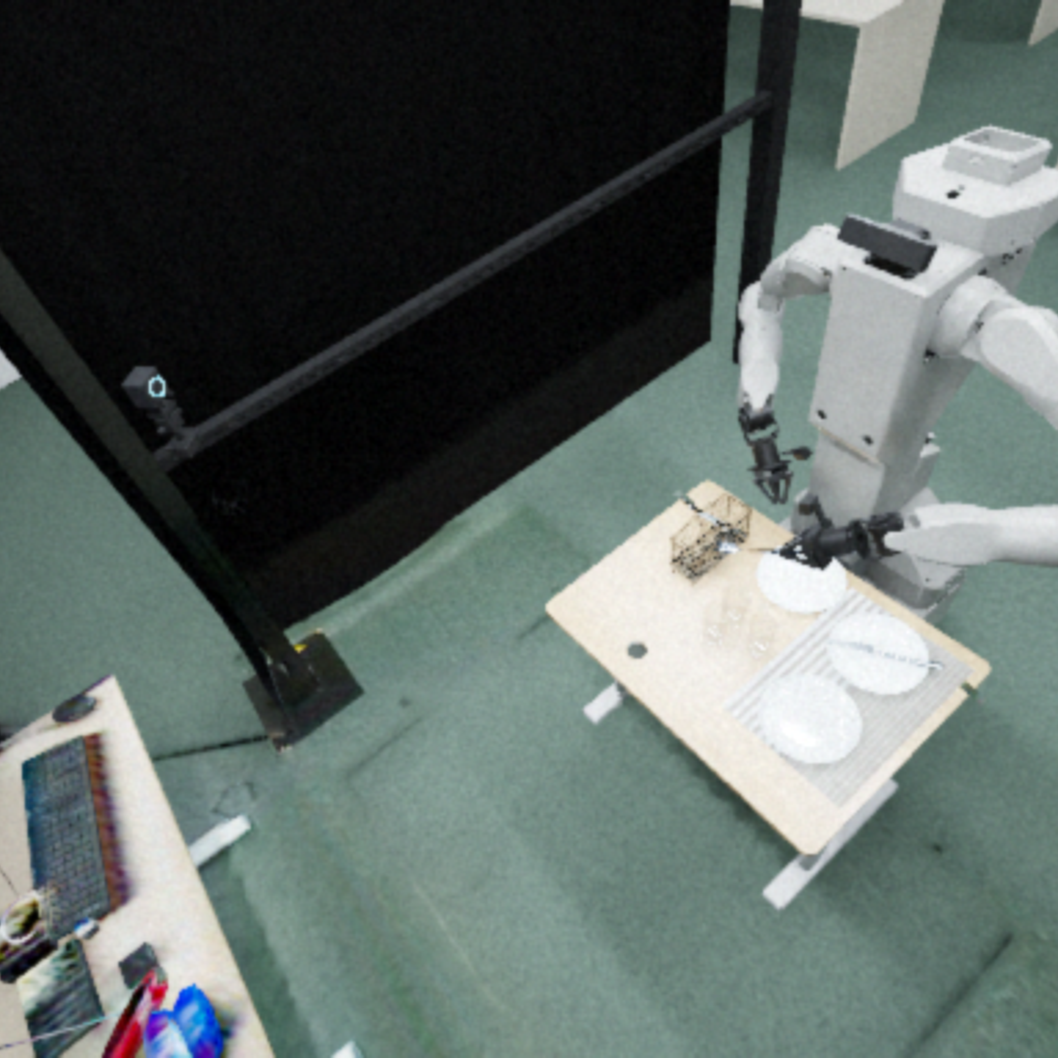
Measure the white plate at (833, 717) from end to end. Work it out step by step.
Physical size ≈ 19.8 cm
Edge pixels: (761, 719), (859, 719)
Size in pixels = 859 - 761 = 98 px
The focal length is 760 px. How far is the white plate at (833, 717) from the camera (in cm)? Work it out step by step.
Depth = focal length × physical size / size in pixels = 760 × 19.8 / 98 = 153.6 cm
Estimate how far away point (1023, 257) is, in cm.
150.9
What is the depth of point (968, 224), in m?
1.369
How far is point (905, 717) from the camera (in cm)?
158.1
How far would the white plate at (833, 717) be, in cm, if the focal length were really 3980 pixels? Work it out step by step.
Depth = focal length × physical size / size in pixels = 3980 × 19.8 / 98 = 804.1 cm
